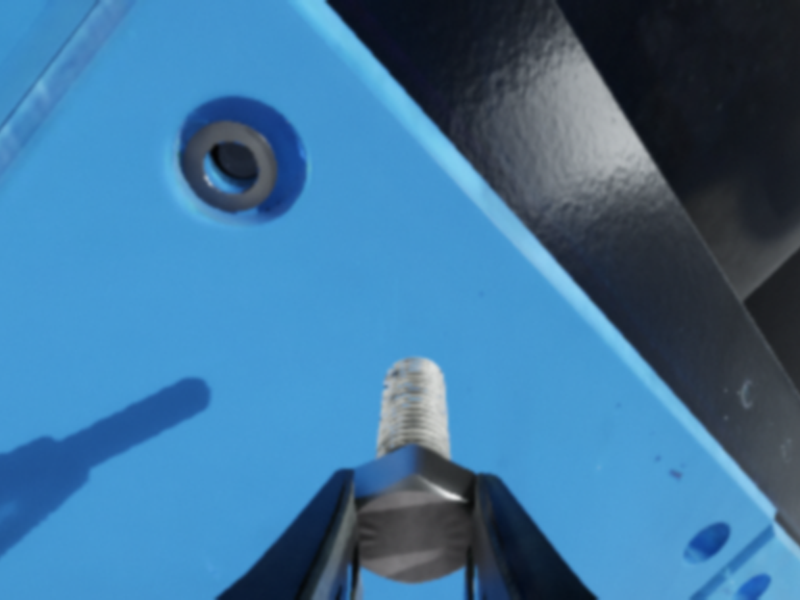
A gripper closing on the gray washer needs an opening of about three centimetres.
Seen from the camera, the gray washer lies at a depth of sixteen centimetres.
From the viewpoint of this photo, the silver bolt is nine centimetres away.
